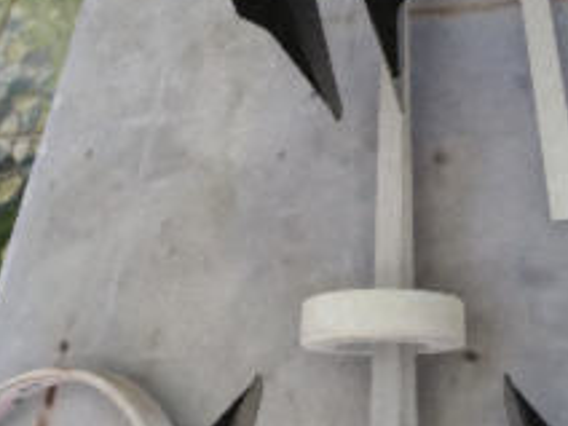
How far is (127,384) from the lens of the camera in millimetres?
188

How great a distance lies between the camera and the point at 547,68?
6.40 inches

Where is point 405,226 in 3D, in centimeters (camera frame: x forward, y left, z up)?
(15.7, -3.5, -0.3)

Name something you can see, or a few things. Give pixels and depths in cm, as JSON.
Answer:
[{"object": "white tape roll", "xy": [438, 317], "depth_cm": 12.7}]

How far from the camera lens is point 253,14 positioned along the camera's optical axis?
0.388 feet

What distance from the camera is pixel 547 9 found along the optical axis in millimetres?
169

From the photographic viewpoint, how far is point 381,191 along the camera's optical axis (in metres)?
0.16

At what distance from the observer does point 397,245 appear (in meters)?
0.15

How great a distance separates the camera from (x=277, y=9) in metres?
0.12

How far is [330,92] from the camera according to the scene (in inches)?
5.36
